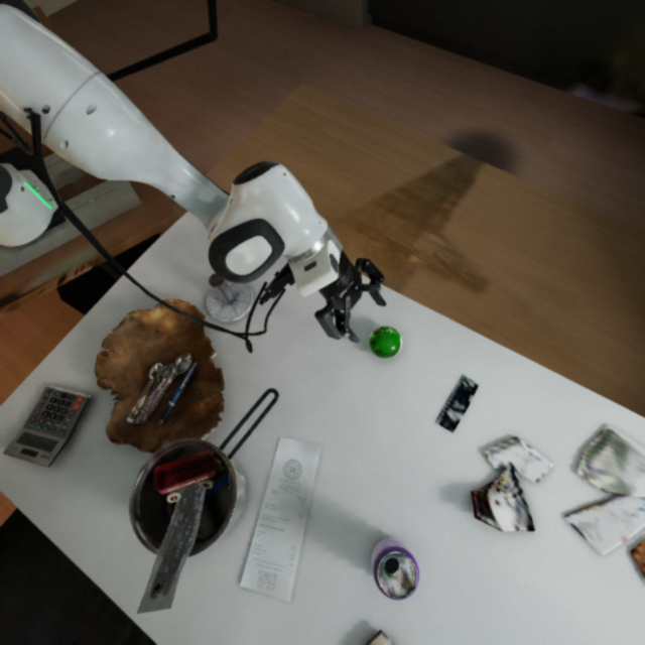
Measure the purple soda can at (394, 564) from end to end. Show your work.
True size ≈ 9.5 cm
Opposite edges: (388, 539), (403, 599)
Apparent size = √((403 − 388)² + (599 − 539)²) = 62 px
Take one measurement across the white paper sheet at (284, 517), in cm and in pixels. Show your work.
True size ≈ 8.2 cm
Opposite edges: (260, 511), (305, 523)
Apparent size = √((305 − 260)² + (523 − 511)²) = 47 px
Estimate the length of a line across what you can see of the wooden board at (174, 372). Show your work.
True size ≈ 20.0 cm
Opposite edges: (112, 389), (213, 363)
Apparent size = √((213 − 112)² + (389 − 363)²) = 104 px
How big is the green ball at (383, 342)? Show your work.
True size ≈ 6.6 cm
Opposite edges: (368, 342), (402, 342)
Apparent size = 402 − 368 = 34 px
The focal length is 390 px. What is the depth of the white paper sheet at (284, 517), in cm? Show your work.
Depth = focal length × true size ÷ apparent size = 390 × 8.2 ÷ 47 = 68.0 cm
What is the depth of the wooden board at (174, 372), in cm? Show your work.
Depth = focal length × true size ÷ apparent size = 390 × 20.0 ÷ 104 = 75.0 cm
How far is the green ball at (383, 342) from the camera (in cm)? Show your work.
Depth = focal length × true size ÷ apparent size = 390 × 6.6 ÷ 34 = 75.7 cm
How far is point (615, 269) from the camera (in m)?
1.638
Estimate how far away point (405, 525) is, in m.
0.664
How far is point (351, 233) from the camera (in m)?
1.804
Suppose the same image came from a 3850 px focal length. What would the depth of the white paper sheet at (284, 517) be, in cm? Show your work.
Depth = focal length × true size ÷ apparent size = 3850 × 8.2 ÷ 47 = 671.7 cm
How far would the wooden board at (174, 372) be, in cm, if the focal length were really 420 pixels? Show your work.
Depth = focal length × true size ÷ apparent size = 420 × 20.0 ÷ 104 = 80.8 cm
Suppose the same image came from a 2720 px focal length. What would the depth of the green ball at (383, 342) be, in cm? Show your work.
Depth = focal length × true size ÷ apparent size = 2720 × 6.6 ÷ 34 = 528.0 cm
